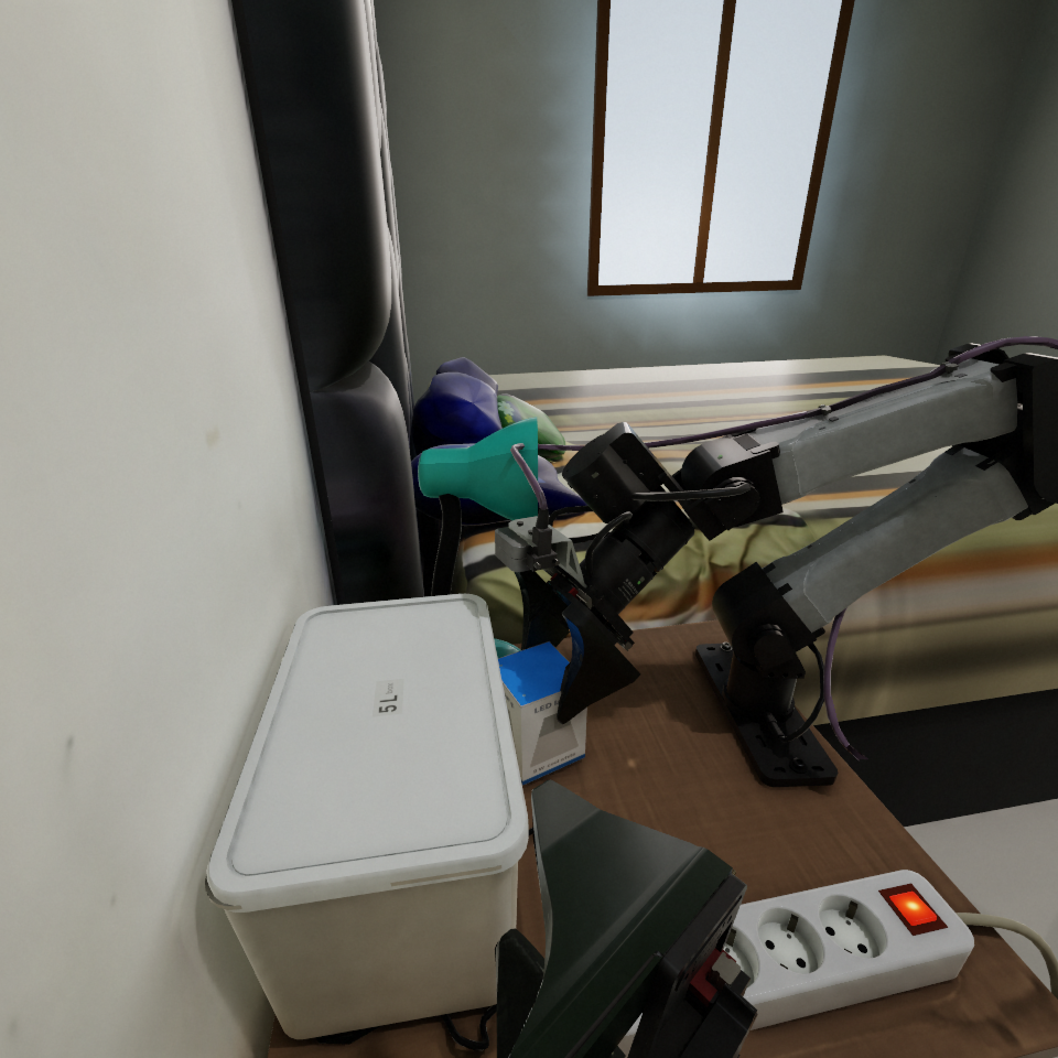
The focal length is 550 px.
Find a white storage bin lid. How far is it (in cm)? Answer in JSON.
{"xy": [344, 802], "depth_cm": 31.2}
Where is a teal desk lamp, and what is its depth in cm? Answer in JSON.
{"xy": [447, 561], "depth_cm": 56.3}
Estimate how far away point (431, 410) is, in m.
1.03
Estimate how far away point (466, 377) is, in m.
1.28
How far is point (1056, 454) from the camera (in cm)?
41.9
